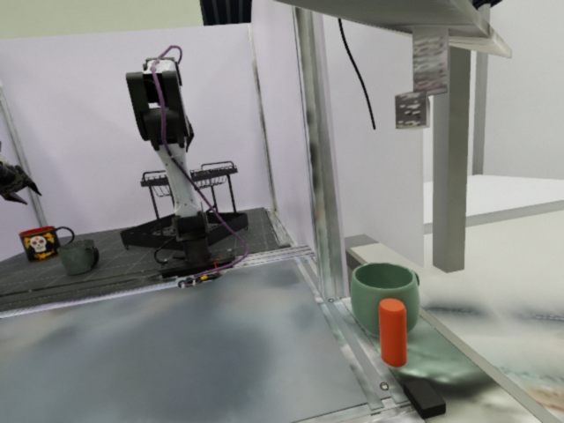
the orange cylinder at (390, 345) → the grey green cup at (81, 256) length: 85.9 cm
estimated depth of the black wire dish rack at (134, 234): 90.9 cm
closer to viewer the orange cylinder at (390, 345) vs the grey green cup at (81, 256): the orange cylinder
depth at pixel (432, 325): 37.8 cm
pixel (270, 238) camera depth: 88.9 cm
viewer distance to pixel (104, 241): 115.1 cm
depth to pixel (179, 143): 53.7 cm
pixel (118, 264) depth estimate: 81.9 cm
